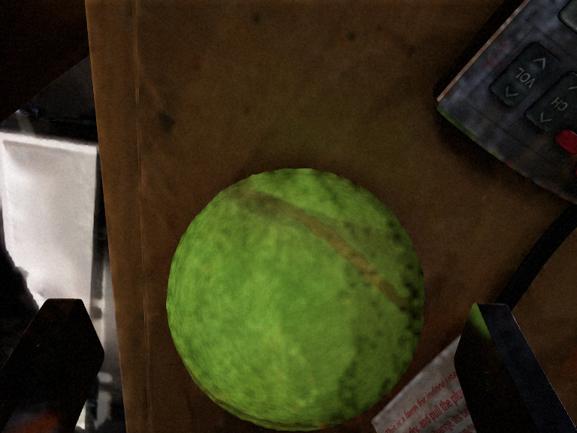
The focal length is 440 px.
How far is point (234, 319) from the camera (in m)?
0.08
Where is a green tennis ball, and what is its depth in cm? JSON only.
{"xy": [252, 303], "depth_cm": 8.0}
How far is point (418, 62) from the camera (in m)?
0.11
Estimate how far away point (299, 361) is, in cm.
7.9
